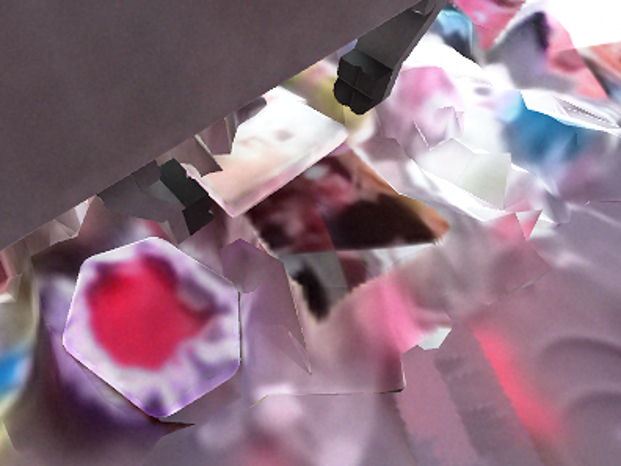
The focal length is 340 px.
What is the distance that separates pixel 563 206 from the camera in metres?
0.170

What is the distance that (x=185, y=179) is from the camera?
9.4cm

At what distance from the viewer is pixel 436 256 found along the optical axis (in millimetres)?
133

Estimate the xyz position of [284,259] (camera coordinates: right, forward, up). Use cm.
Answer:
(-1.0, 11.4, -0.9)

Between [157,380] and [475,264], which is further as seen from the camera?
[475,264]

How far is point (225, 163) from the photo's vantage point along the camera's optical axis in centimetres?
12.9

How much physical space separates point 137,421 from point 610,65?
274 mm

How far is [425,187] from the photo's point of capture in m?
0.156

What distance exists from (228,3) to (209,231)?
85 millimetres

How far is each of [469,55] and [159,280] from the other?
0.689 feet

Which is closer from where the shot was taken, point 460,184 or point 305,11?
point 305,11

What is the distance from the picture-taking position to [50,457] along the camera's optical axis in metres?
0.085

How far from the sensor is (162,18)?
4.2cm

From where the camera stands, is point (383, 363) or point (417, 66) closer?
point (383, 363)

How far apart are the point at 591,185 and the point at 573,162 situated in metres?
0.014

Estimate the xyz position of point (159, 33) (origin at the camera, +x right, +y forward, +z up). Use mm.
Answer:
(-21, 43, 27)

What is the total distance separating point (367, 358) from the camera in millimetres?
114

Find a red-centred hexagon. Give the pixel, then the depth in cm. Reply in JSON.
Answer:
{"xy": [151, 331], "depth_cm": 10.1}
